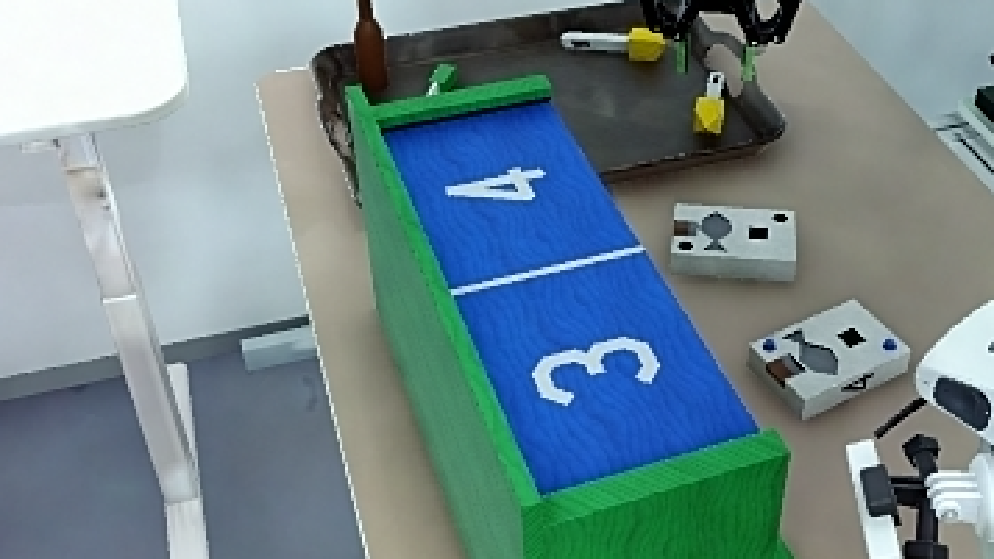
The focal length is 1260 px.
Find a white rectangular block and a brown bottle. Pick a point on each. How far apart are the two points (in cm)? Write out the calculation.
White rectangular block: pixel (761, 254), depth ≈ 100.6 cm
Brown bottle: pixel (368, 40), depth ≈ 117.2 cm
Gap across the image ≈ 40.3 cm
Depth gap = 117.2 - 100.6 = 16.6 cm
Total distance = √(gap across the image² + depth gap²) = √(40.3² + 16.6²) = 43.6 cm
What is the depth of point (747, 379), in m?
0.928
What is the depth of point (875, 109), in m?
1.221
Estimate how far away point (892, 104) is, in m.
1.230
